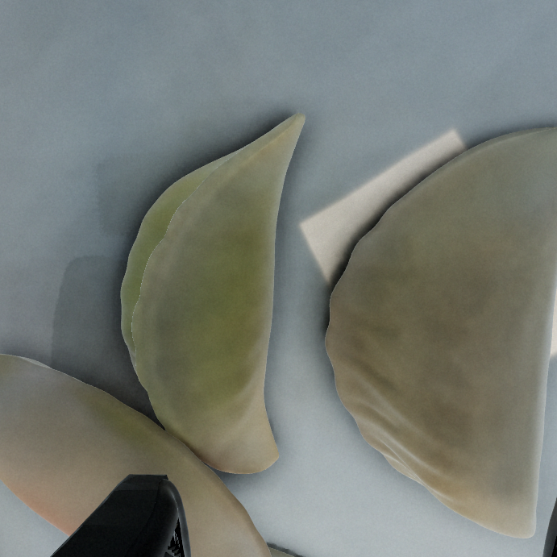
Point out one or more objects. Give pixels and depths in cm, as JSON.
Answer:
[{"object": "green dumpling", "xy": [195, 309], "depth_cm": 10.1}, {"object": "beige dumpling", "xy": [484, 317], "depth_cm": 9.6}]

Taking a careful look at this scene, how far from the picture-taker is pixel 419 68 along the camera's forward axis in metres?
0.11

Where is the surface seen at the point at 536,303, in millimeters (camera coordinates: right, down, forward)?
(29, 3, 95)

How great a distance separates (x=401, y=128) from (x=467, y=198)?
0.01 meters

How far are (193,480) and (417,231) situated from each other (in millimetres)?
42

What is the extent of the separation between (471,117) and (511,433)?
0.04 meters

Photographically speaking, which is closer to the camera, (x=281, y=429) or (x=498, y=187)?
(x=498, y=187)

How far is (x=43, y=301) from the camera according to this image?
0.405ft

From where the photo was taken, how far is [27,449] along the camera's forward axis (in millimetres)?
106

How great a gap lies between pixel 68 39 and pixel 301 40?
0.096ft

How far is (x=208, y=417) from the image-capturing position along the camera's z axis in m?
0.11

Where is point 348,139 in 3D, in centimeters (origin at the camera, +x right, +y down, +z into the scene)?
(0.9, -1.8, 11.4)

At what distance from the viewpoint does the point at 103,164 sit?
0.383 feet

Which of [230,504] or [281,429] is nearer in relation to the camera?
[230,504]

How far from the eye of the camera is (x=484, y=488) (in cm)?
10.0

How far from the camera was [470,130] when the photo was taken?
11.3 cm

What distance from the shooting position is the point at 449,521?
0.431 feet
